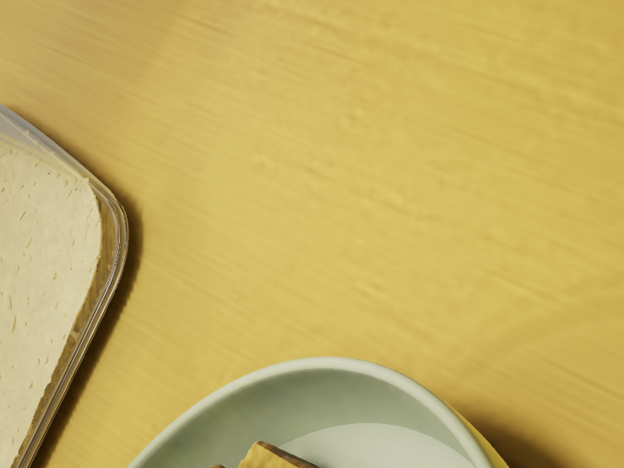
From this vantage point, how far off is the spot at [589, 459]?
54.4 cm
What is the depth value of the spot at [512, 240]?
59.2 cm
If I'm looking through this camera, how far away is the spot at [353, 172]?
65.4 cm
Can you tell me which is farther away, the spot at [485, 461] or the spot at [240, 445]?
the spot at [240, 445]
Please report the distance between the lens and the spot at [197, 191].
71.3 cm
How far off is the spot at [278, 307] from whoever took this picture?
66.0 cm
how far is it the spot at [240, 445] to the spot at [353, 172]
8.4 cm
Compute the norm of the vector from the spot at [512, 240] to the spot at [589, 459].
7.0 cm
